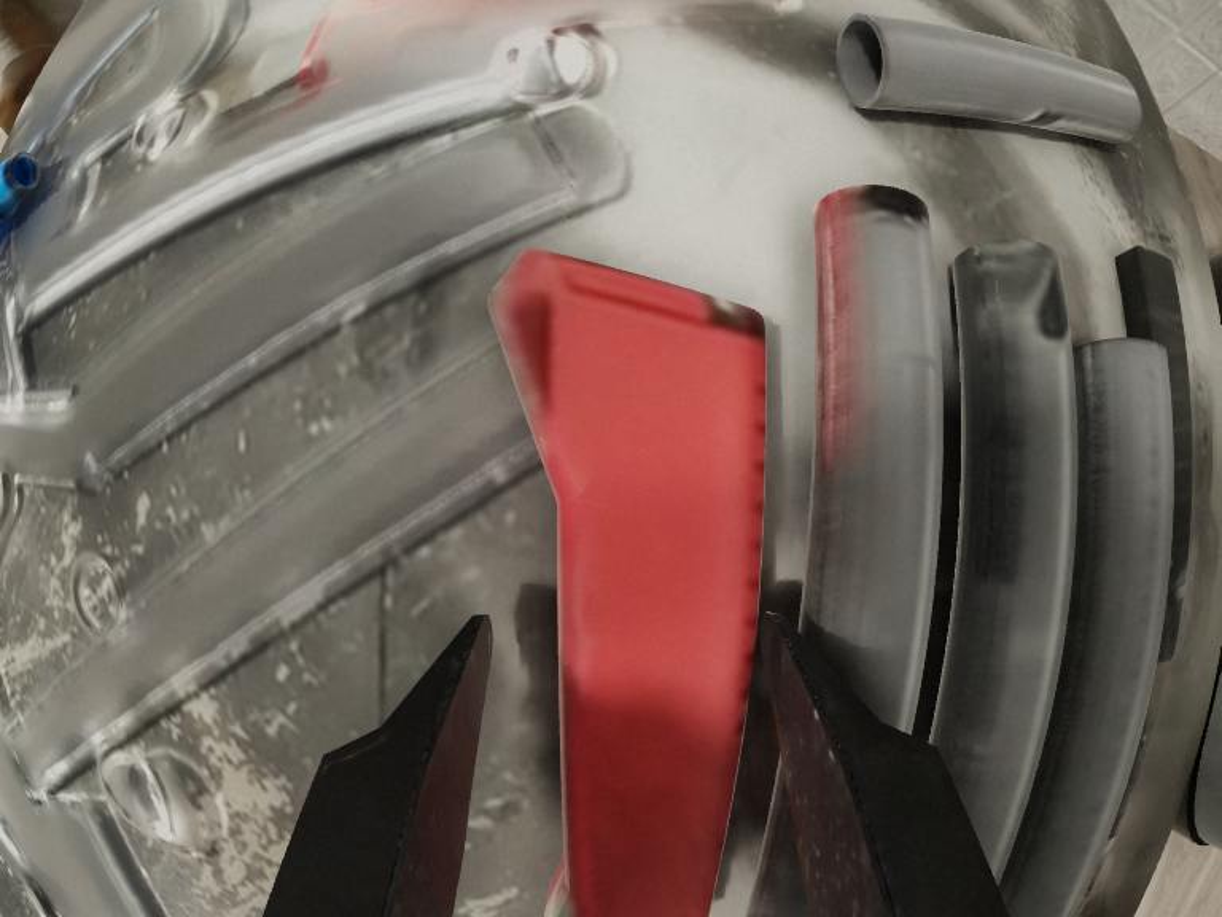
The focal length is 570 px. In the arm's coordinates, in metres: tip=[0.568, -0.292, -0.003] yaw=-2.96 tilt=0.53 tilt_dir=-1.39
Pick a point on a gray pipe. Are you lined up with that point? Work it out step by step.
Gray pipe: pixel (883, 351)
Going straight down, the gripper lands at: (626, 615)
Error right in the image ≈ 0.037 m
Error up in the image ≈ 0.041 m
Image right, in the arm's axes = (cos(yaw), sin(yaw)) = (cos(-2.96), sin(-2.96)) = (-0.984, -0.181)
Image up, in the arm's axes = (-sin(yaw), cos(yaw)) = (0.181, -0.984)
Move = error right × image right + error up × image up = 0.037 × (-0.984, -0.181) + 0.041 × (0.181, -0.984) = (-0.029, -0.047) m
Goal = tip + move = (0.568, -0.292) + (-0.029, -0.047) = (0.539, -0.339) m
Distance to move = √((-0.029)² + (-0.047)²) = 0.055 m
Lined up (within 0.02 m)? 0.055 ≥ 0.02, so no
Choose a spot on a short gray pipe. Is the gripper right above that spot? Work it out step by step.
Short gray pipe: pixel (1033, 77)
Going straight down, the gripper lands at: (626, 615)
Error right in the image ≈ 0.093 m
Error up in the image ≈ 0.112 m
Image right, in the arm's axes = (cos(yaw), sin(yaw)) = (cos(-2.96), sin(-2.96)) = (-0.984, -0.181)
Image up, in the arm's axes = (-sin(yaw), cos(yaw)) = (0.181, -0.984)
Move = error right × image right + error up × image up = 0.093 × (-0.984, -0.181) + 0.112 × (0.181, -0.984) = (-0.071, -0.127) m
Goal = tip + move = (0.568, -0.292) + (-0.071, -0.127) = (0.497, -0.419) m
Distance to move = √((-0.071)² + (-0.127)²) = 0.145 m
Lined up (within 0.02 m)? 0.145 ≥ 0.02, so no
